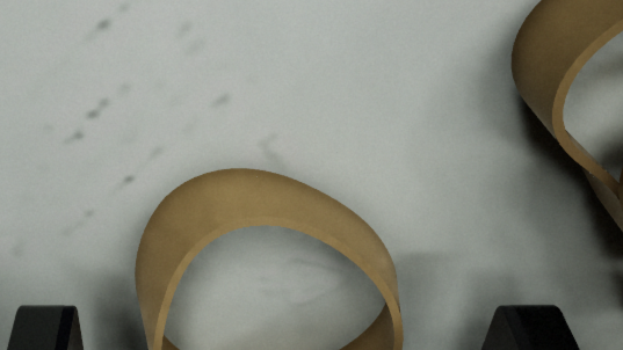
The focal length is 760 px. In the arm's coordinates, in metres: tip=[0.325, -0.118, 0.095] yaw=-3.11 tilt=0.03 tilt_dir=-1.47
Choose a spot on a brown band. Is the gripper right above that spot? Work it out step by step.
Brown band: pixel (544, 73)
Where the gripper would land: (272, 260)
Error right in the image ≈ 0.027 m
Error up in the image ≈ 0.037 m
Image right, in the arm's axes = (cos(yaw), sin(yaw)) = (cos(-3.11), sin(-3.11)) = (-1.000, -0.032)
Image up, in the arm's axes = (-sin(yaw), cos(yaw)) = (0.032, -1.000)
Move = error right * image right + error up * image up = 0.027 * (-1.000, -0.032) + 0.037 * (0.032, -1.000) = (-0.026, -0.038) m
Target = tip + move = (0.325, -0.118) + (-0.026, -0.038) = (0.299, -0.156) m
Length of the move = sqrt((-0.026)^2 + (-0.038)^2) = 0.046 m
Lined up (within 0.02 m)? 0.046 >= 0.02, so no
